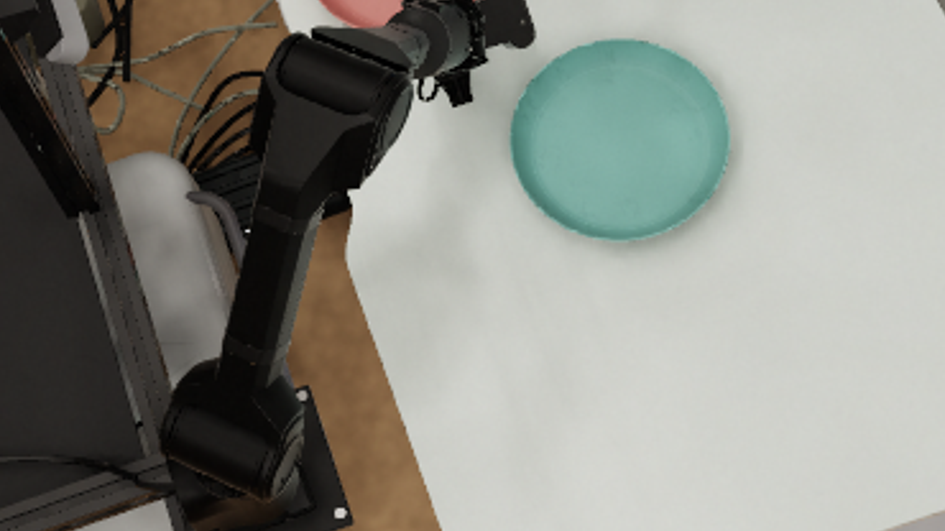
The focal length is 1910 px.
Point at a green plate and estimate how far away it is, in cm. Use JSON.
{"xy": [573, 151], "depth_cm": 176.1}
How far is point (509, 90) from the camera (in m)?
1.80
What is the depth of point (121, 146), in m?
2.69
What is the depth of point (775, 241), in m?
1.71
